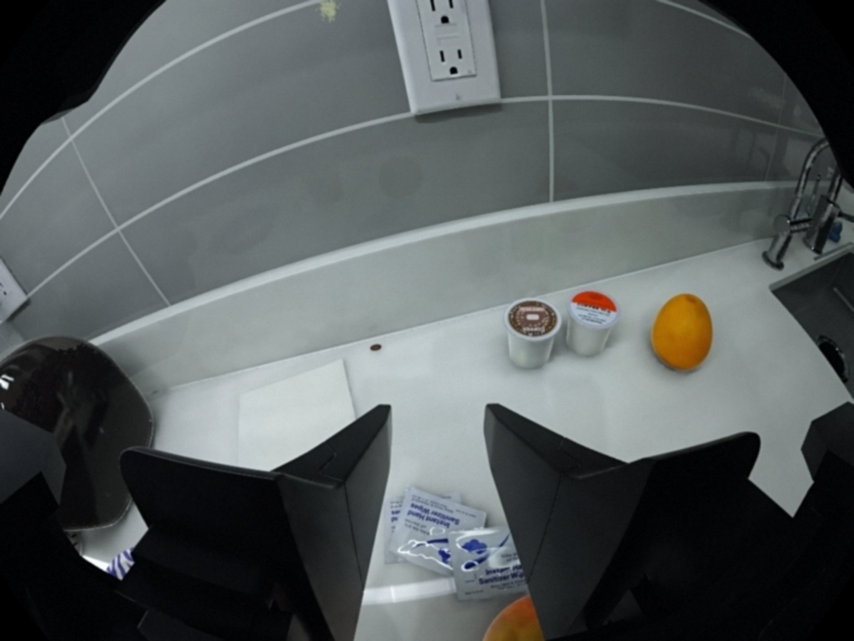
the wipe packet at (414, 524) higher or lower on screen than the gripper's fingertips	Lower.
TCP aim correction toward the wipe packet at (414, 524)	11 millimetres left; 131 millimetres down.
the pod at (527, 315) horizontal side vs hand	Right.
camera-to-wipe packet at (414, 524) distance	211 millimetres.
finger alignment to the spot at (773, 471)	293 millimetres right; 107 millimetres down.
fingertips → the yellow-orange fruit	245 millimetres.
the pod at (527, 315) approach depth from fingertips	167 millimetres.
